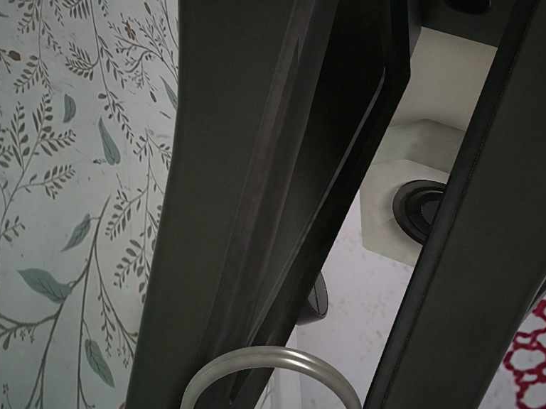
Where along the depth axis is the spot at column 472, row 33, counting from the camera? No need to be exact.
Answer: 0.13 meters
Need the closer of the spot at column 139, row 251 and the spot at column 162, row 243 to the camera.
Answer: the spot at column 162, row 243
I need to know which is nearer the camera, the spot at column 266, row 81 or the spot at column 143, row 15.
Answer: the spot at column 266, row 81
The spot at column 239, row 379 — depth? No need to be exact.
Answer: 0.09 meters
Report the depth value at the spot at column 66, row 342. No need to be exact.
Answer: 0.44 meters
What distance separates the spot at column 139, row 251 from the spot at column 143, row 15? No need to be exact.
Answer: 0.21 meters
